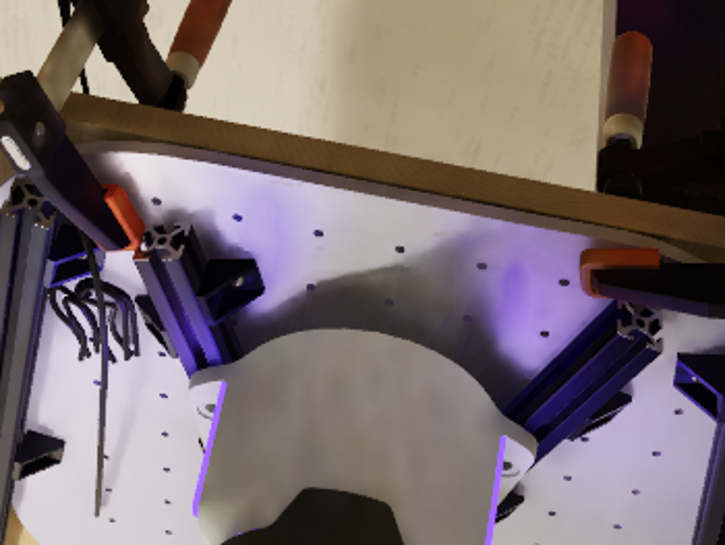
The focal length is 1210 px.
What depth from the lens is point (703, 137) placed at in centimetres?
60.9

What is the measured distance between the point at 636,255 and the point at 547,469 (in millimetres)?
187

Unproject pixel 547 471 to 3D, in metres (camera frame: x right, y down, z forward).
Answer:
(0.108, 0.116, 0.705)

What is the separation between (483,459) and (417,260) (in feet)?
0.344

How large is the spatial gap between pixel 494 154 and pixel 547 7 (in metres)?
0.259

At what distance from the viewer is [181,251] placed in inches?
23.02

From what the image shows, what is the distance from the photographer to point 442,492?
574mm

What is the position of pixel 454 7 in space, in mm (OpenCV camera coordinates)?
(117, -337, 1575)

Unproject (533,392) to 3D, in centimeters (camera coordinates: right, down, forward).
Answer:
(9.0, 6.3, 63.9)

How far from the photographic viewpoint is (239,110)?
1761 mm

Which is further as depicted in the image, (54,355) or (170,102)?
(54,355)

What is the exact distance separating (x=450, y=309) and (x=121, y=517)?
332mm

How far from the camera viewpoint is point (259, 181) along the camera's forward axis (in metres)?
0.571

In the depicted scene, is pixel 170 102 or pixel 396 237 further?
pixel 170 102

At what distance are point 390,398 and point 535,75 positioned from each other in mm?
1125

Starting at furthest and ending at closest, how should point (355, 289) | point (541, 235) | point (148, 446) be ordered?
point (148, 446) → point (355, 289) → point (541, 235)

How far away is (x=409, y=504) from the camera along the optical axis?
0.556 m

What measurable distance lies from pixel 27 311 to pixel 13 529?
318 millimetres

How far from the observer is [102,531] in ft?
2.767

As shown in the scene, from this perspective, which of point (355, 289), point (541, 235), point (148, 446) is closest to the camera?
point (541, 235)

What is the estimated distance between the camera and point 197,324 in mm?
616

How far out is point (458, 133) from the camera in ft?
5.677

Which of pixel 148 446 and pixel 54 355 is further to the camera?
pixel 148 446
